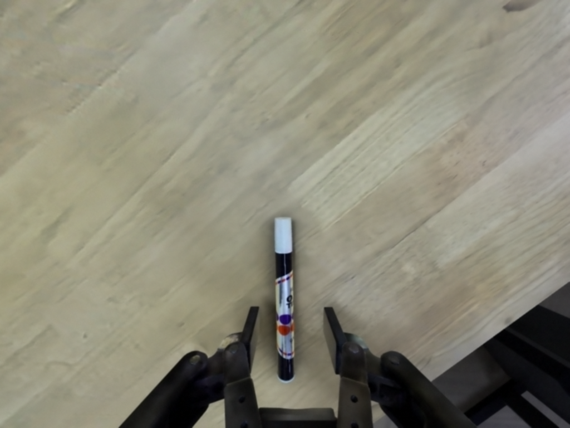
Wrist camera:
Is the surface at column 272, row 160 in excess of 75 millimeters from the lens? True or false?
True.

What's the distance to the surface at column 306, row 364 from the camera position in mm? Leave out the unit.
177

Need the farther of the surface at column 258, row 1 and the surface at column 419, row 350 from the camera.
surface at column 419, row 350

